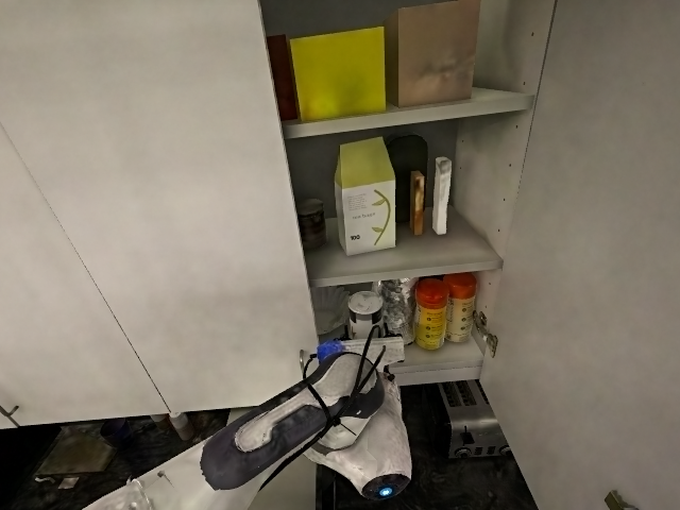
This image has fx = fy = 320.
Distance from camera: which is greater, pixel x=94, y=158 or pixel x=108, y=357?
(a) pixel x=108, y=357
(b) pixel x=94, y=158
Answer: a
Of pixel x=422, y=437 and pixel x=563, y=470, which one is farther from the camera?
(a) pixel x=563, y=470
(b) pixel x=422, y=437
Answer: b
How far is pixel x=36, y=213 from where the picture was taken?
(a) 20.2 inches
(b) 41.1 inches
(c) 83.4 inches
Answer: a
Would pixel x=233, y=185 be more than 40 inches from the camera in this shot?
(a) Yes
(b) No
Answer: b
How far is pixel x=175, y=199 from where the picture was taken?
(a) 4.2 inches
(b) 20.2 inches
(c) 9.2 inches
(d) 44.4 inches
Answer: b
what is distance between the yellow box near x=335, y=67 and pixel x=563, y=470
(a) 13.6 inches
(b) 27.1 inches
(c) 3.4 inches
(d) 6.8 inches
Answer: b
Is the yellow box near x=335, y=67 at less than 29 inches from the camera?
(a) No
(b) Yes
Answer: b
